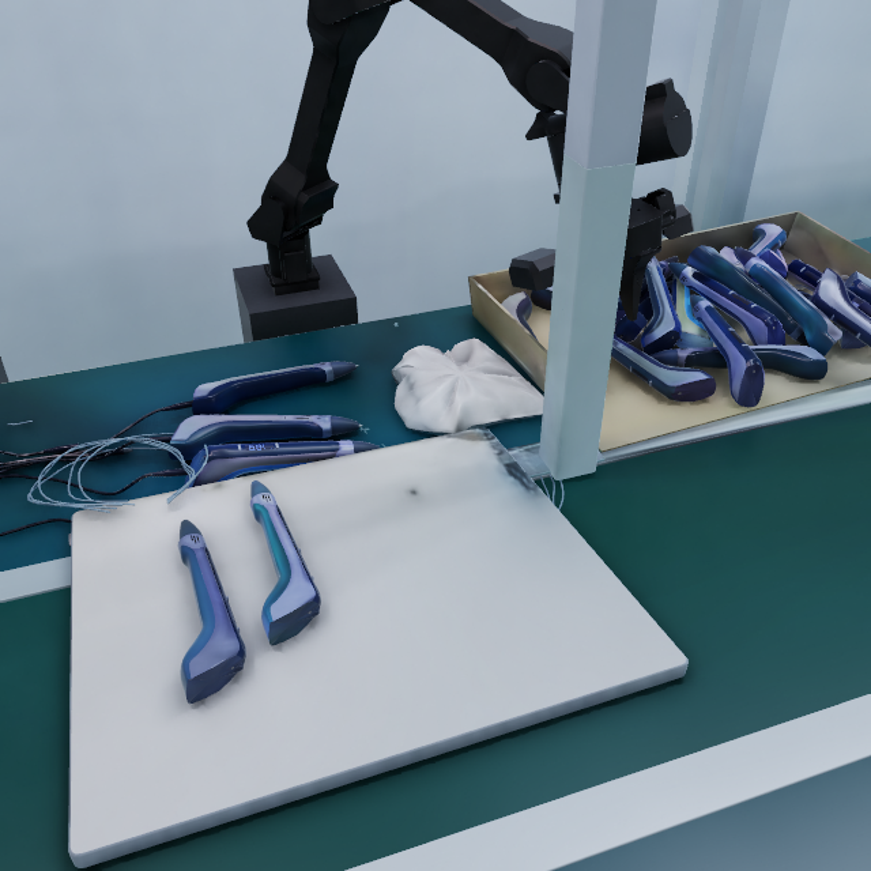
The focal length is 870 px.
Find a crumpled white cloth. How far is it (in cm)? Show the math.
Pixel: (433, 402)
Edges: (396, 395), (523, 377)
Size in pixels = sqrt((523 - 396)^2 + (395 - 377)^2) = 128 px
Physical size: about 13.6 cm
Depth = focal length * physical size / size in pixels = 870 * 13.6 / 128 = 92.4 cm
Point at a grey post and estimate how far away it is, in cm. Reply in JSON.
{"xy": [598, 68], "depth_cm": 60.8}
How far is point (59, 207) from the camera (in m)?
2.12
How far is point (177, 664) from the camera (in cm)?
63.4
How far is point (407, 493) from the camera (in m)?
0.79
